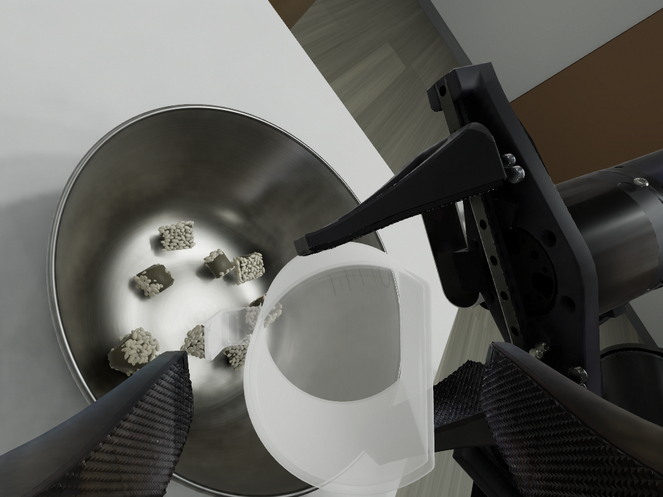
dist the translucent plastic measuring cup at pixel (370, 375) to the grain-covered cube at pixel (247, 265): 222 mm
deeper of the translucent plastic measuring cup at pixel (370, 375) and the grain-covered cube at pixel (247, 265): the grain-covered cube
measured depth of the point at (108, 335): 252 mm
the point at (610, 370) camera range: 352 mm
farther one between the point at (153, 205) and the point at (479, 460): the point at (479, 460)
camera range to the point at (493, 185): 146 mm
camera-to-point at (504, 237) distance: 182 mm
